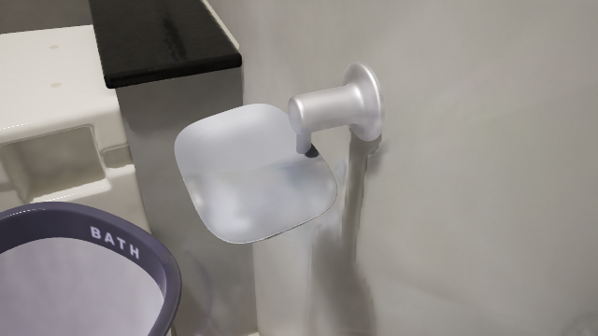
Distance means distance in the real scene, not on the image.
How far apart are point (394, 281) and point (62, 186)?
64.1cm

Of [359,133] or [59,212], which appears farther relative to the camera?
[59,212]

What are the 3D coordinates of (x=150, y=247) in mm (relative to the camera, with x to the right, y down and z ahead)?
(-189, 102, 617)

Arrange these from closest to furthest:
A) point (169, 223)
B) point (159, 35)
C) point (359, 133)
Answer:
point (359, 133) < point (159, 35) < point (169, 223)

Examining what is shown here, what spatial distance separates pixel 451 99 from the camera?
214 millimetres

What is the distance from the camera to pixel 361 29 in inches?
10.83

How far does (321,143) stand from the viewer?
1.222 ft

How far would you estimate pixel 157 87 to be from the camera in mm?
530

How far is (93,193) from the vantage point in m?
0.771

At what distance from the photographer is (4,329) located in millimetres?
707

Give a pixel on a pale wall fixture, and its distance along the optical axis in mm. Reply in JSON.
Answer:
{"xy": [252, 160], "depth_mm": 297}

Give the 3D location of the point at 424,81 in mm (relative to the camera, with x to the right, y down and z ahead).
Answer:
(60, -41, 230)

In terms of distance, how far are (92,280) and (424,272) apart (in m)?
0.615

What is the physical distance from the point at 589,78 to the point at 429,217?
119mm

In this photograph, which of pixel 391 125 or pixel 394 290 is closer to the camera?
pixel 391 125

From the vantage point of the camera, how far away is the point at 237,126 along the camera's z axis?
32.0cm

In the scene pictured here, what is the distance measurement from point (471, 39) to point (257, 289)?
0.664 m

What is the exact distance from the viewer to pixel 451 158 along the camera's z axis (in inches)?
8.81
